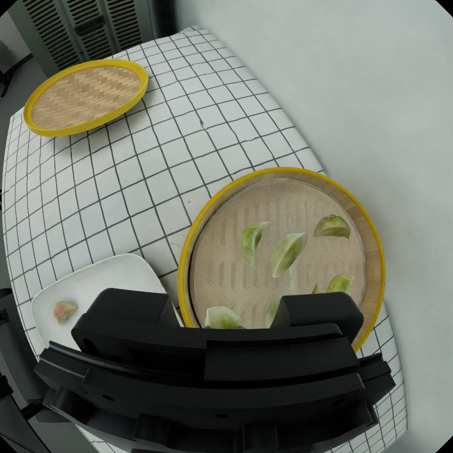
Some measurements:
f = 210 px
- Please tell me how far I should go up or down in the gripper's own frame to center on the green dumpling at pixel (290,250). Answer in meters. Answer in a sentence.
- The up/down offset of the green dumpling at pixel (290,250) from the tool axis, in the gripper's frame, is 0.012 m up.
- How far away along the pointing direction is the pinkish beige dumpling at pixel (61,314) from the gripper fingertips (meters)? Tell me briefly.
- 0.046 m forward.
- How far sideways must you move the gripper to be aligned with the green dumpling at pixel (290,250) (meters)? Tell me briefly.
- Something like 0.076 m to the right.
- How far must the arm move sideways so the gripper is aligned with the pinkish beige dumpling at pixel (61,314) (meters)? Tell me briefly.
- Approximately 0.230 m to the left.
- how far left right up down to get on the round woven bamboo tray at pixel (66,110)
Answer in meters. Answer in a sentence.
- I'd say 0.302 m to the left and 0.227 m up.
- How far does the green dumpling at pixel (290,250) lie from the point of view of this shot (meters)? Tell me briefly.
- Roughly 0.239 m from the viewpoint.
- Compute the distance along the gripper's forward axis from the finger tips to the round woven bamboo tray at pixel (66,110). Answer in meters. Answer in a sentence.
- The round woven bamboo tray at pixel (66,110) is 0.231 m ahead.
